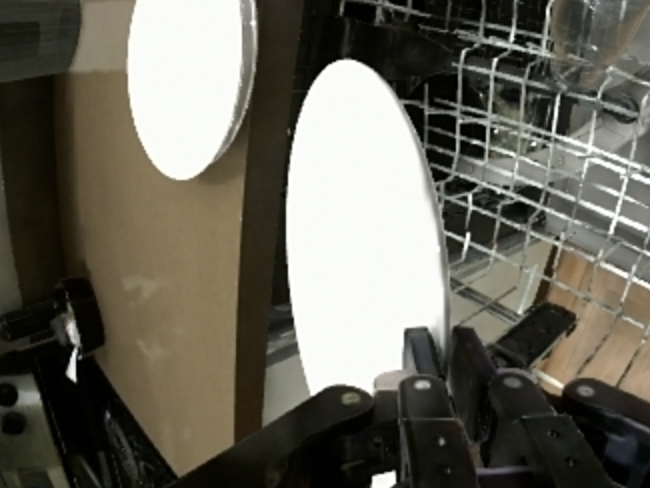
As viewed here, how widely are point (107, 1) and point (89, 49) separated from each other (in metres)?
0.095

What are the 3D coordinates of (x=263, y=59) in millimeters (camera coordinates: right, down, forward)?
(-46, -136, 359)

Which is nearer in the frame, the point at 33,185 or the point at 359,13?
the point at 33,185

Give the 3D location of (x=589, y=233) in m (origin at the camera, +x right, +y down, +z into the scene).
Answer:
(0.491, -0.026, 0.868)

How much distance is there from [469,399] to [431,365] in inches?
0.63

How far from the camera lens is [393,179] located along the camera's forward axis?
195 mm

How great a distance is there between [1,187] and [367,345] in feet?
2.782

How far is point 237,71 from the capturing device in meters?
0.320

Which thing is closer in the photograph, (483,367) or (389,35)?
(483,367)

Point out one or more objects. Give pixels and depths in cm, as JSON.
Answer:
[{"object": "clear glass", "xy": [585, 3], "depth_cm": 31.9}]

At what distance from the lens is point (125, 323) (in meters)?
0.710

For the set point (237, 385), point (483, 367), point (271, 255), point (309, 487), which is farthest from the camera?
point (237, 385)

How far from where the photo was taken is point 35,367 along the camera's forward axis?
0.891 m

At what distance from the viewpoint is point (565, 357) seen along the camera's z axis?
45.58 inches

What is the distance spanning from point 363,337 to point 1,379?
930mm

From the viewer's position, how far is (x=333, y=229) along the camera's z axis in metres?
0.273

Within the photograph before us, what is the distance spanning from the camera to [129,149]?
1.846 feet

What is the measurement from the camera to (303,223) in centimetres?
31.6
